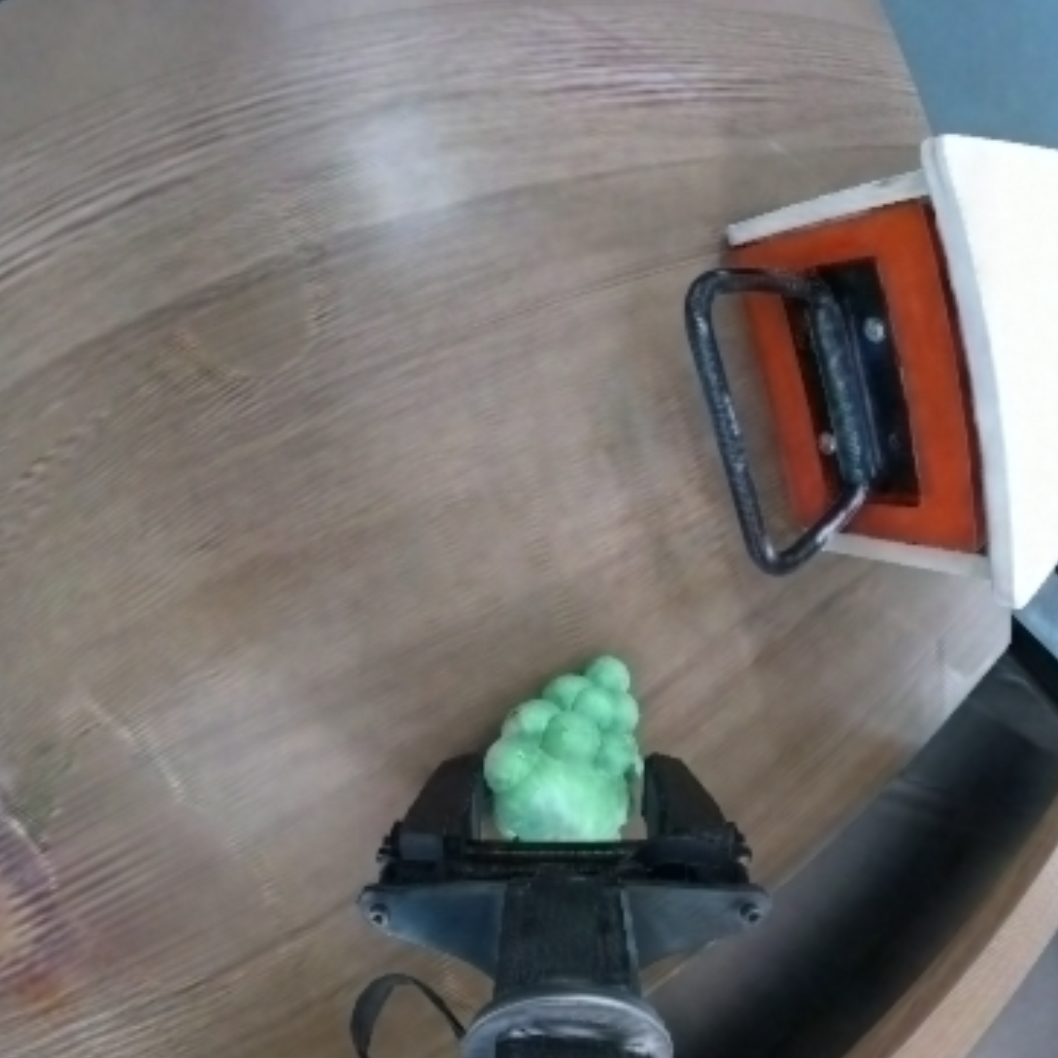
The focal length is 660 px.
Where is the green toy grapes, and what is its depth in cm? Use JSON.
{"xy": [578, 730], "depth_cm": 18.9}
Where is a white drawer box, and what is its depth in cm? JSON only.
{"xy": [928, 429], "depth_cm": 18.9}
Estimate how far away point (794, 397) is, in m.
0.235
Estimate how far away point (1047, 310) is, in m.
0.169
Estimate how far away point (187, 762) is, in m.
0.168
